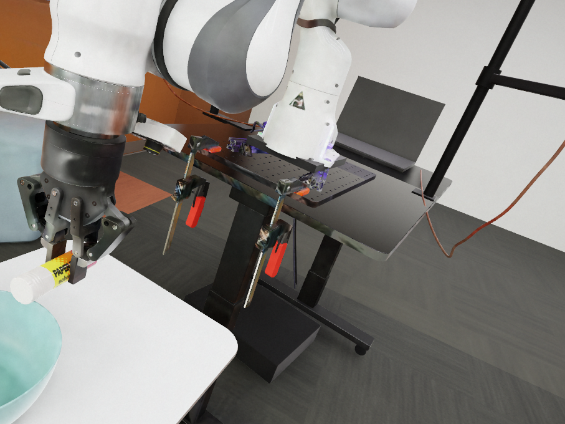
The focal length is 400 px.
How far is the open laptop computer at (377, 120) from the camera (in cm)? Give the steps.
Actual span ≈ 34.1 cm
Endpoints: (343, 106), (427, 140)
Span in pixels = √((427 − 343)² + (140 − 106)²) = 91 px
Depth = focal length × actual span / span in pixels = 400 × 34.1 / 91 = 149.9 cm
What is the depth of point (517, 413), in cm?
165.9
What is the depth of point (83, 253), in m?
0.434
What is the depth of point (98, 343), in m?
0.515
